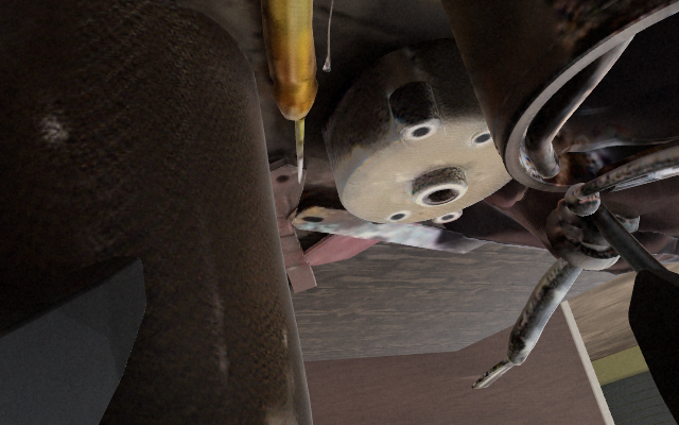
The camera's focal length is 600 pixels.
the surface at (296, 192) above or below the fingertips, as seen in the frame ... above
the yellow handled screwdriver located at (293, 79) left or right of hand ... left
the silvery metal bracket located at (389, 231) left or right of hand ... right
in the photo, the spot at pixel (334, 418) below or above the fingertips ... below
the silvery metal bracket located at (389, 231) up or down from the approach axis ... down
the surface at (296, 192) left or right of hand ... left
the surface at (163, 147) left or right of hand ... left
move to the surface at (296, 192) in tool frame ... 3.3 cm to the left; 4.3 cm down; 18.5 cm forward
